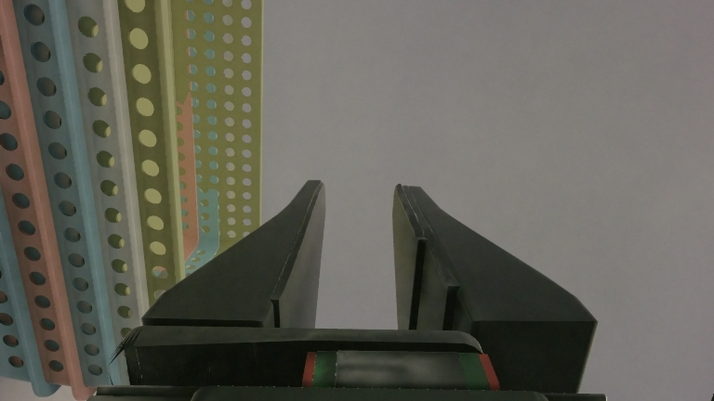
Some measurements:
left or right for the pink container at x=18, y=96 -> Left.
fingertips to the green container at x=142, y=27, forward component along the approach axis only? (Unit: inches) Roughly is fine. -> Around 2 inches.
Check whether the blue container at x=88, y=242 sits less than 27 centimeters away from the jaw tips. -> Yes.
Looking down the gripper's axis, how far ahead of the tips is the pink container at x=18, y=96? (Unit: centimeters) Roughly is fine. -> Around 5 centimeters.
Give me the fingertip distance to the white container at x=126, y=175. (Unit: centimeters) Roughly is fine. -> Around 12 centimeters.
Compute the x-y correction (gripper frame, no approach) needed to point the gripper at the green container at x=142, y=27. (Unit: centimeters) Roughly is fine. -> Left 9 centimeters, up 7 centimeters.
